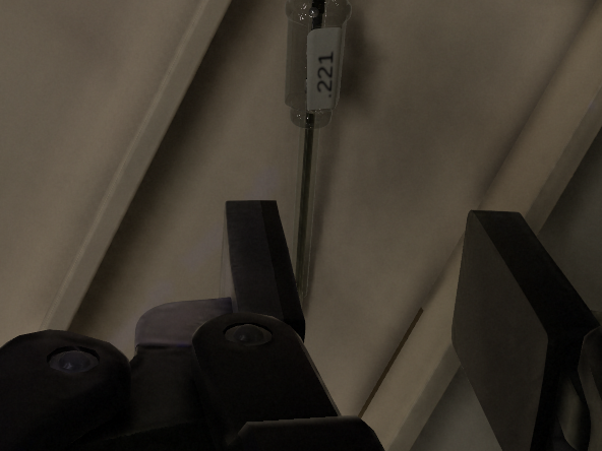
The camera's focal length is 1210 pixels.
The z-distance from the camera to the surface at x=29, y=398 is 11 cm.
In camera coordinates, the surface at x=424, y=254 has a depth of 33 cm.
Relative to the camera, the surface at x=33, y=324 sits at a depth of 32 cm.
